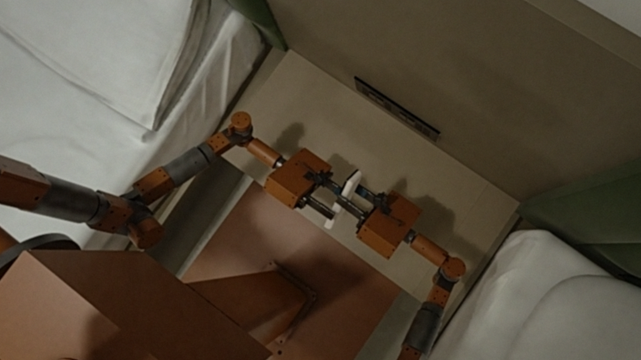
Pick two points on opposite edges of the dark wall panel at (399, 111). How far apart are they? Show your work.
True size ≈ 26.9 cm
Opposite edges: (354, 81), (438, 137)
Size in the image = √((438 − 354)² + (137 − 81)²) = 101 px
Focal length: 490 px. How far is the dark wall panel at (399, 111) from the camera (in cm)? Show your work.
Depth = focal length × true size / size in the image = 490 × 26.9 / 101 = 130.5 cm
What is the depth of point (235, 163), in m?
1.410
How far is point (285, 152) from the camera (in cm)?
140.5
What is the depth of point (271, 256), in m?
1.458
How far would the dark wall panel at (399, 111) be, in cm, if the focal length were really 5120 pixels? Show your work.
Depth = focal length × true size / size in the image = 5120 × 26.9 / 101 = 1363.6 cm
